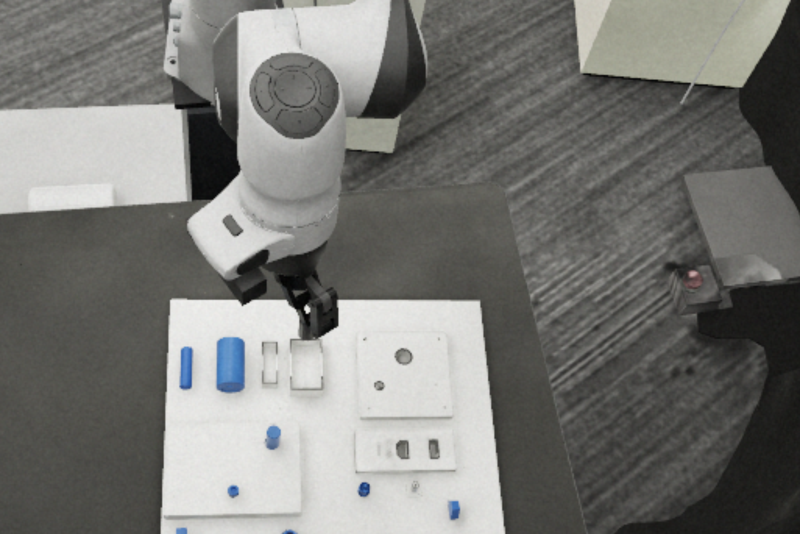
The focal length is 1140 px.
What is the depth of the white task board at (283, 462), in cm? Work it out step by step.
Physical size ≈ 38.2 cm
Endpoints: (163, 462), (497, 462)
Size in the image = 497 − 163 = 334 px
Distance = focal length × physical size / size in the image = 1140 × 38.2 / 334 = 130.4 cm
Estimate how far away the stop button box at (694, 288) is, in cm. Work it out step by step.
Physical size ≈ 9.6 cm
Endpoints: (687, 267), (702, 312)
Size in the image = √((702 − 687)² + (312 − 267)²) = 47 px
Distance = focal length × physical size / size in the image = 1140 × 9.6 / 47 = 232.9 cm
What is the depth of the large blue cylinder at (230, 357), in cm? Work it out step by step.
Physical size ≈ 6.5 cm
Endpoints: (230, 337), (230, 393)
Size in the image = 393 − 337 = 56 px
Distance = focal length × physical size / size in the image = 1140 × 6.5 / 56 = 132.3 cm
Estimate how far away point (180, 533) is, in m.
1.222
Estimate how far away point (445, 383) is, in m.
1.368
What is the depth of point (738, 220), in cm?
246.3
